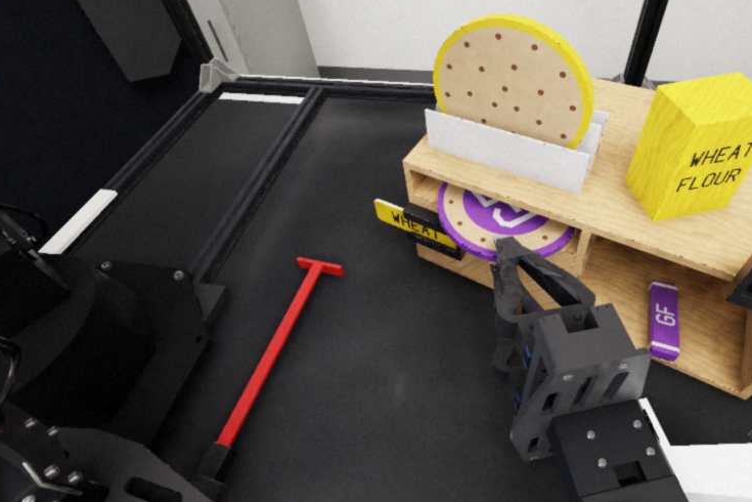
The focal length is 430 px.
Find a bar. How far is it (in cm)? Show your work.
Position in the image: (668, 314)
Opposite edges: (663, 281), (663, 359)
Apparent size = 359 - 281 = 78 px
Physical size: about 6.4 cm
Distance from the camera = focal length * physical size / apparent size = 430 * 6.4 / 78 = 35.3 cm
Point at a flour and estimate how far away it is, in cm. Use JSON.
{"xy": [692, 139], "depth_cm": 22.7}
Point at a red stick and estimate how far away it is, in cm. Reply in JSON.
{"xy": [216, 461], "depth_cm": 30.0}
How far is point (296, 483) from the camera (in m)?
0.301
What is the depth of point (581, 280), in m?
0.387
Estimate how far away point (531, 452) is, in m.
0.265
